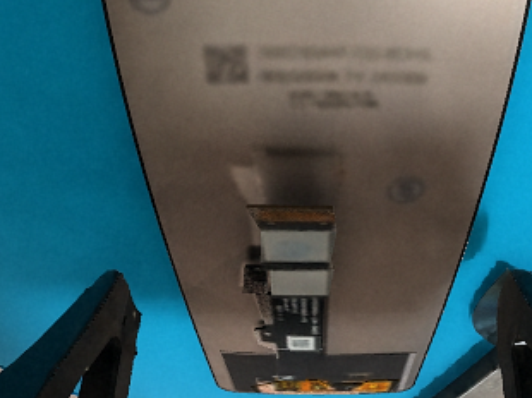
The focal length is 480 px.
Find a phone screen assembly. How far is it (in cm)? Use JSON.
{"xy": [268, 12], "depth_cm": 7.7}
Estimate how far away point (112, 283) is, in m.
0.093
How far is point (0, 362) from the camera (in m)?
0.172
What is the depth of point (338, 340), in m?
0.138
